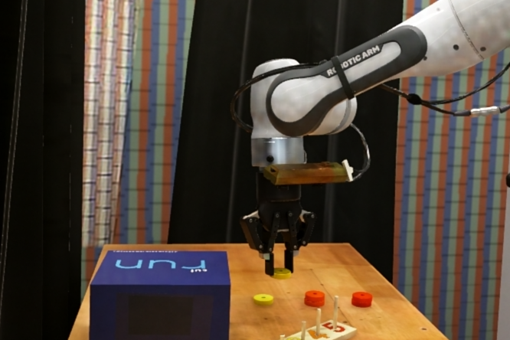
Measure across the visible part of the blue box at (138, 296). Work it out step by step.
True size ~ 19.0 cm
Edge pixels: (89, 296), (230, 298)
Size in the image = sqrt((230 - 89)**2 + (298 - 296)**2) = 141 px
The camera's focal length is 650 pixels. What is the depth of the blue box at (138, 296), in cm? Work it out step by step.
Depth = focal length * true size / size in the image = 650 * 19.0 / 141 = 87.6 cm
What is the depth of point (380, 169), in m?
1.780
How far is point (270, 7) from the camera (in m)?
1.712
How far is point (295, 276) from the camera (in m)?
1.350
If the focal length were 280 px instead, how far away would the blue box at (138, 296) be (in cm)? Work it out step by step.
Depth = focal length * true size / size in the image = 280 * 19.0 / 141 = 37.7 cm
